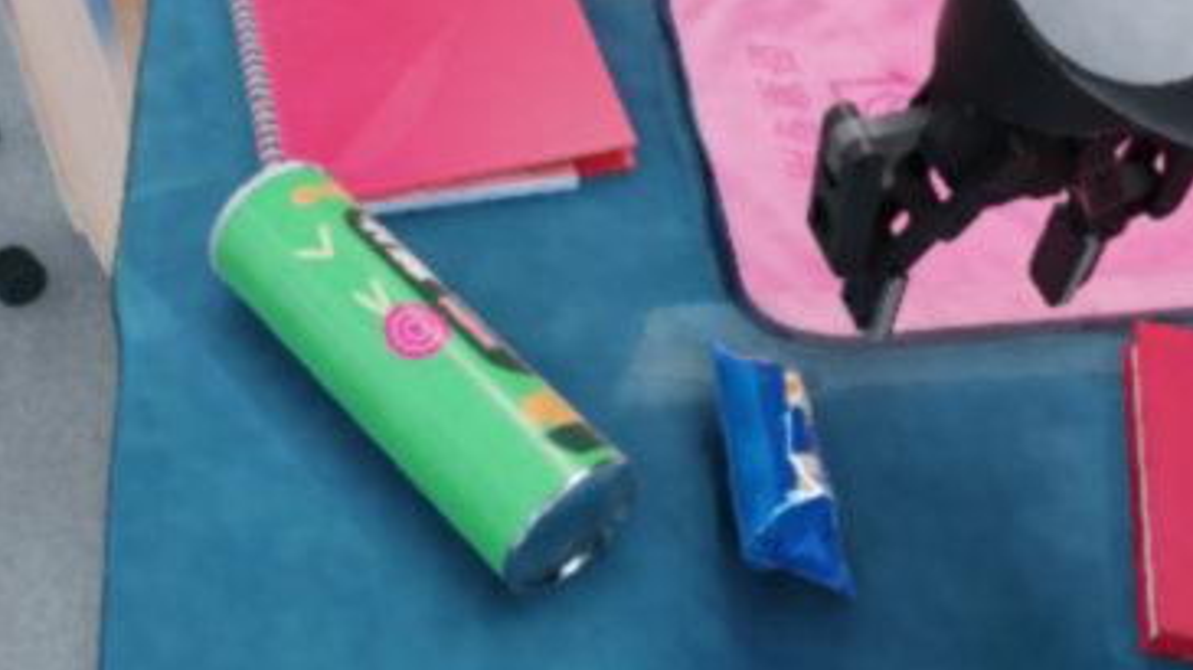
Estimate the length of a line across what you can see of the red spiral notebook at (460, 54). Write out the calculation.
Actual size: about 18.2 cm
Opposite edges: (248, 95), (591, 29)
Size in pixels = sqrt((591 - 248)^2 + (95 - 29)^2) = 349 px
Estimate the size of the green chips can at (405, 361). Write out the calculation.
Actual size: about 21.2 cm
Opposite edges: (243, 199), (596, 552)
Size in pixels = sqrt((596 - 243)^2 + (552 - 199)^2) = 499 px
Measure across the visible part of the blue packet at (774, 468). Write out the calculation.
Actual size: about 3.7 cm
Opposite edges: (729, 478), (823, 458)
Size in pixels = sqrt((823 - 729)^2 + (478 - 458)^2) = 96 px
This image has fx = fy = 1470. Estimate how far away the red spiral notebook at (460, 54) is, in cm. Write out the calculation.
Distance = focal length * actual size / size in pixels = 1470 * 18.2 / 349 = 76.7 cm
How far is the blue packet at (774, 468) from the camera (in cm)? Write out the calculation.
Distance = focal length * actual size / size in pixels = 1470 * 3.7 / 96 = 56.7 cm
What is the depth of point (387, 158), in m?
0.72
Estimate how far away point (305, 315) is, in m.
0.61
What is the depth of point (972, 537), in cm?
60.2
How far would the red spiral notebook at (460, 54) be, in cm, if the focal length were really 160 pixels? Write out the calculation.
Distance = focal length * actual size / size in pixels = 160 * 18.2 / 349 = 8.3 cm
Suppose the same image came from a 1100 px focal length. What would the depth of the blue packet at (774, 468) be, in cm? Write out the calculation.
Distance = focal length * actual size / size in pixels = 1100 * 3.7 / 96 = 42.4 cm
